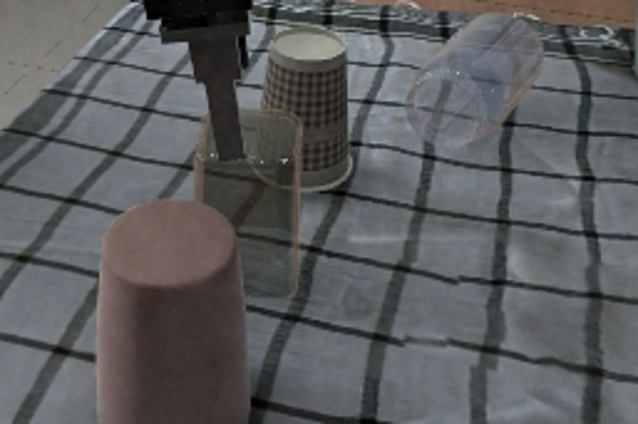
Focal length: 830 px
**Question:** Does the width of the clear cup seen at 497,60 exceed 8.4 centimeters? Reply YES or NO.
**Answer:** NO

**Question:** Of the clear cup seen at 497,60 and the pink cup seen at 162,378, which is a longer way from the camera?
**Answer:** the clear cup

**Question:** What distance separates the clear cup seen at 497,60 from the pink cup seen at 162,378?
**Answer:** 36 centimeters

